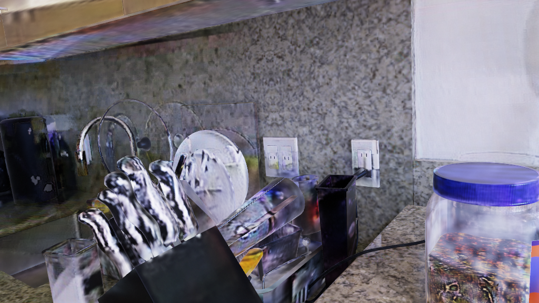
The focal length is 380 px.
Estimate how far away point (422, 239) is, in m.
0.687
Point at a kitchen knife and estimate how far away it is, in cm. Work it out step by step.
Position in the image: (146, 187)
Edge pixels: (142, 206), (159, 195)
Span in pixels = sqrt((159 - 142)^2 + (206 - 195)^2) = 20 px
Physical span: about 2.6 cm
Depth = focal length * physical span / span in pixels = 380 * 2.6 / 20 = 49.4 cm
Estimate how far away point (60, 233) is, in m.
1.357
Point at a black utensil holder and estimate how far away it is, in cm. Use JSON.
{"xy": [340, 240], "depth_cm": 69.8}
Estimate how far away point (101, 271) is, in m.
0.898
